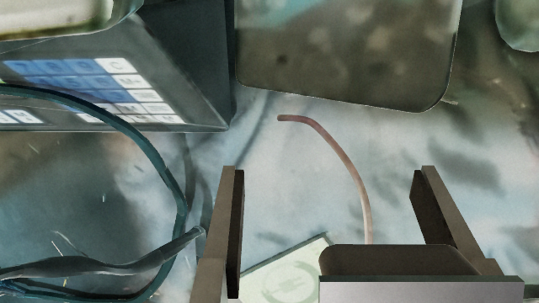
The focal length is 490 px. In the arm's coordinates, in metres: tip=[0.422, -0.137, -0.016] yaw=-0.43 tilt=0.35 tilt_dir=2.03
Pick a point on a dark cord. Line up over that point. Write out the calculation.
Dark cord: at (64, 98)
Spot straight below the gripper: (341, 149)
Offset right in the picture ≈ -0.117 m
Offset up in the picture ≈ 0.017 m
Picture right, in the arm's axes = (cos(yaw), sin(yaw)) = (cos(-0.43), sin(-0.43)) = (0.909, -0.417)
Picture up, in the arm's axes = (-sin(yaw), cos(yaw)) = (0.417, 0.909)
Move = offset right * picture right + offset up * picture up = -0.117 * (0.909, -0.417) + 0.017 * (0.417, 0.909) = (-0.099, 0.064) m
New position = tip + move = (0.422, -0.137) + (-0.099, 0.064) = (0.323, -0.073) m
Length of the move = sqrt((-0.099)^2 + 0.064^2) = 0.118 m
Lined up before the move (within 0.02 m)? 0.118 >= 0.02, so no
